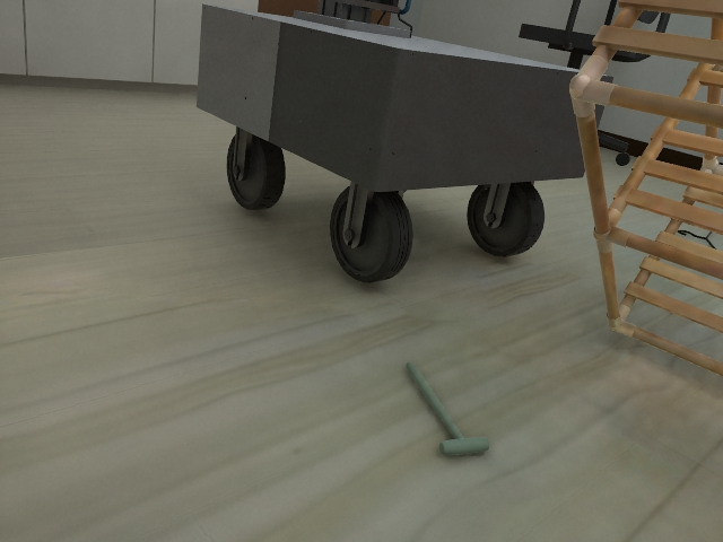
**Question:** Quick one: depth of the surface at (x=314, y=244) in metres?
**Answer:** 1.188

**Question:** Estimate depth: the green mallet at (x=480, y=442). Measure in metres.
**Answer:** 0.674

**Question:** Depth ordering question: the wooden slatted shelf rack at (x=706, y=182) in front of the surface at (x=443, y=177) relative to the camera?
**Answer:** yes

**Question:** How far from the camera would you say the surface at (x=541, y=177) is in metres?
**Answer:** 1.122

**Question:** Find the distance between the surface at (x=316, y=233) and the camera. Measure in metres.
**Answer:** 1.248

**Question:** What is the distance between the camera and the surface at (x=125, y=134) in metres?
**Answer:** 1.734

**Question:** Find the distance between the surface at (x=408, y=227) and the camera. Measure in metres.
**Answer:** 0.975

